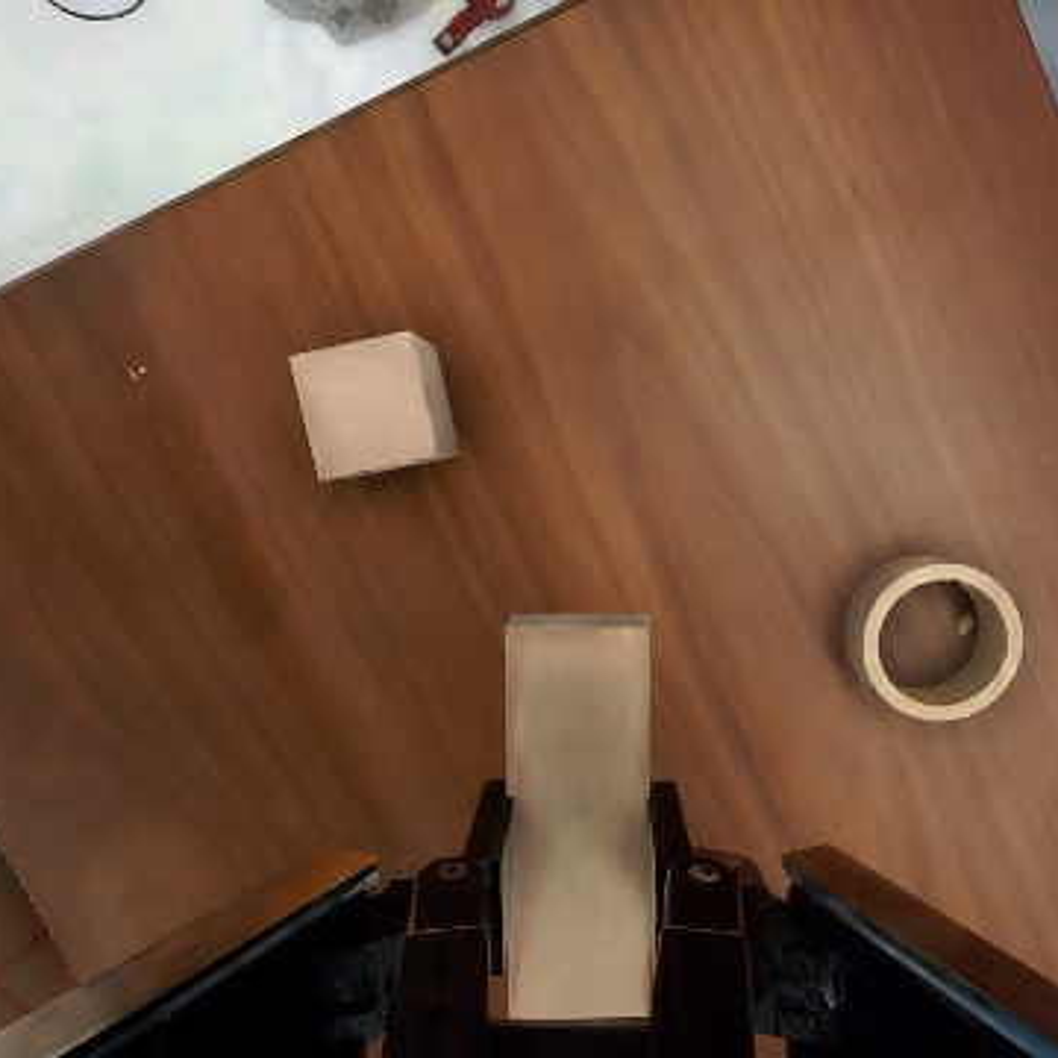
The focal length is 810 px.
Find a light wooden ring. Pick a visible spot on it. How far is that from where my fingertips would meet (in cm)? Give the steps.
Where the fingertips would meet: pixel (580, 823), depth: about 17.6 cm
Light wooden ring: pixel (859, 624), depth: about 20.5 cm
Forward = object depth - fingertip depth = 20.5 - 17.6 = 2.9 cm
Right of the fingertips: about 7.1 cm
Down from the fingertips: about -4.0 cm
Distance = sqrt(forward^2 + right^2 + down^2) = sqrt(2.9^2 + 7.1^2 + (-4.0)^2) = 8.6 cm
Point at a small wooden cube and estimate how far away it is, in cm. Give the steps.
Location: (362, 404)
Edges: (306, 420), (443, 390)
Size in the image = sqrt((443 - 306)^2 + (420 - 390)^2) = 140 px
Physical size: about 3.3 cm
Distance = focal length * physical size / size in the image = 810 * 3.3 / 140 = 19.1 cm
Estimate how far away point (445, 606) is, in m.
0.216
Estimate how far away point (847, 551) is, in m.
0.215
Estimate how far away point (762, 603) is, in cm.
21.7
